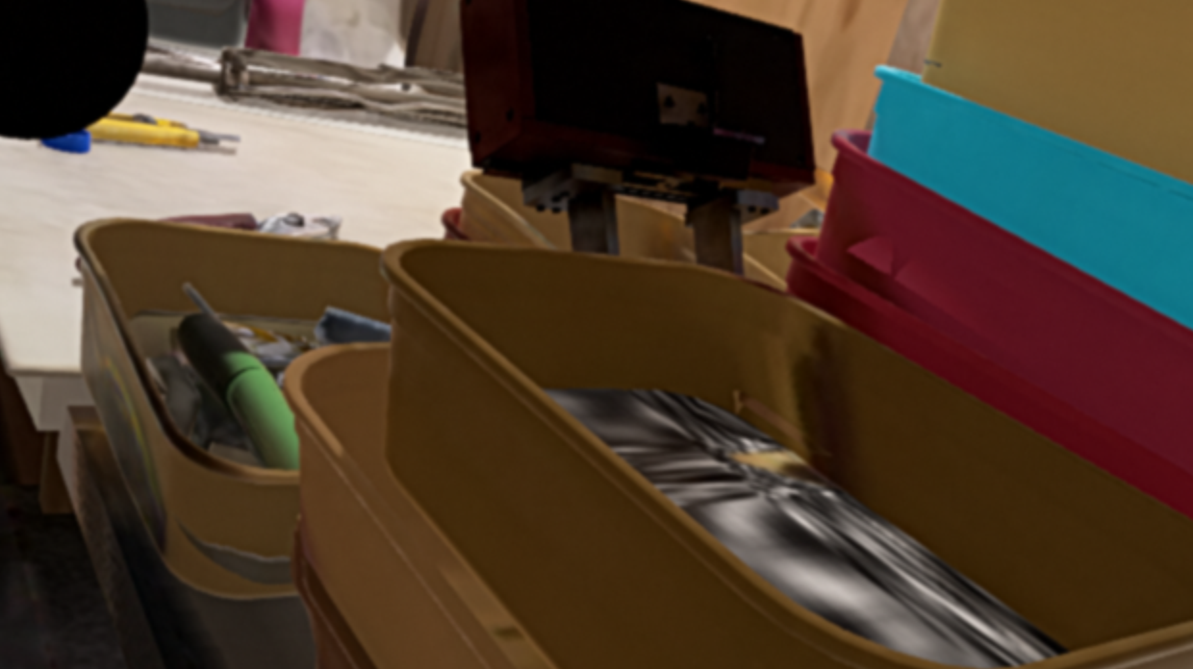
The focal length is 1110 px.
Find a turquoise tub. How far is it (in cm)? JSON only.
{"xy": [1115, 204], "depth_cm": 30.1}
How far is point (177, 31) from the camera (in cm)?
128.0
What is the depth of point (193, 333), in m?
0.455
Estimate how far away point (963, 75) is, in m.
0.343
